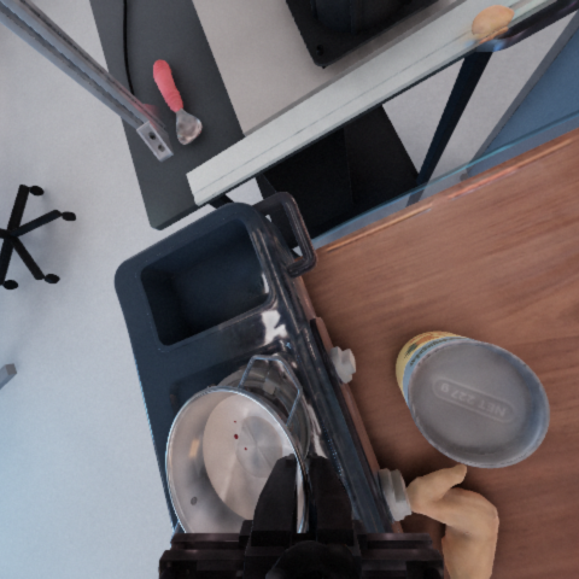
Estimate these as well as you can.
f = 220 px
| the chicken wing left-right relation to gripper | Right. |
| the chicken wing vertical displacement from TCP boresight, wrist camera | Down 5.4 cm. |
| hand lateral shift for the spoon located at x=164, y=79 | Left 16.2 cm. |
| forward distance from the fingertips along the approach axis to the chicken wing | 3.2 cm. |
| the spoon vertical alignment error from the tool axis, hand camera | Up 36.3 cm. |
